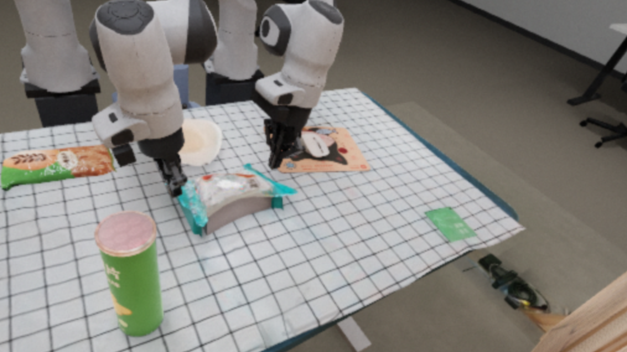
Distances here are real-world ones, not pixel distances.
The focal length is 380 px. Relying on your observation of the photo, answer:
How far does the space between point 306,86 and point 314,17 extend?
0.12 m

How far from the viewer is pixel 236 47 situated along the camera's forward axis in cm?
116.7

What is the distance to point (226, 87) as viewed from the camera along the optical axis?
121.7 cm

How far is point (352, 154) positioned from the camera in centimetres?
105.4

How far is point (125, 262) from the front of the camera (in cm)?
44.7

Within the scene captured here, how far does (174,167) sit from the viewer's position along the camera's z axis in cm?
62.9

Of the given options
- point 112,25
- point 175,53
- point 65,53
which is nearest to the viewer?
point 112,25

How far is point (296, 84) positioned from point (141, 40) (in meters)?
0.30

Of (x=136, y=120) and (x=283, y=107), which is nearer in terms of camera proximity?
(x=136, y=120)

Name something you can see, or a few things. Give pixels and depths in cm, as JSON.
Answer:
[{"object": "green flat packet", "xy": [451, 228], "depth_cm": 90.3}, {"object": "green chips can", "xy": [136, 296], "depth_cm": 49.6}]

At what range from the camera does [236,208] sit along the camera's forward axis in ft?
2.51

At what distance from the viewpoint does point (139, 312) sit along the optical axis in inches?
20.46

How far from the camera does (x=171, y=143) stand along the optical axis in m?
0.60

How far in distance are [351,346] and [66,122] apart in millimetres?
1178

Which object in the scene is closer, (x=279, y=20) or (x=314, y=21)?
(x=314, y=21)

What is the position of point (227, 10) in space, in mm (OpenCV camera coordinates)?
(-251, -481, 1103)

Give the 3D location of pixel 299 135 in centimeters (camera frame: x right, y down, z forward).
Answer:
(-3.0, -8.3, 78.2)

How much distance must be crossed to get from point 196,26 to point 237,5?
581 millimetres
